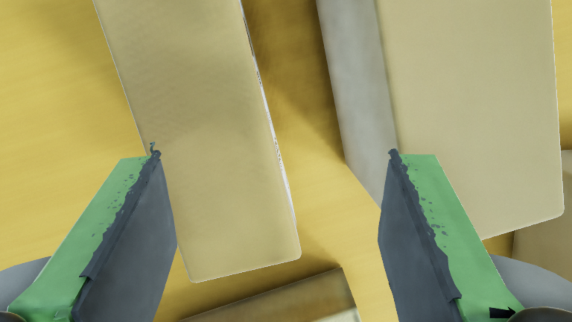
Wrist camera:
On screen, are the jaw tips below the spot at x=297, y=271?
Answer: No.
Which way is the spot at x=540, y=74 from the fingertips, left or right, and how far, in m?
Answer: It comes to 0.077 m right.
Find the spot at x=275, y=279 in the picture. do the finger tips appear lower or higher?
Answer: In the picture, the finger tips appear higher than the spot at x=275, y=279.
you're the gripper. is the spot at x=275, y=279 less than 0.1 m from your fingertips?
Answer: no
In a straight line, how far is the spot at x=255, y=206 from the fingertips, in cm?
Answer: The spot at x=255, y=206 is 5.1 cm away.
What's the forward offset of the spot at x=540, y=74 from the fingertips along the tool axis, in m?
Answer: 0.045 m forward.
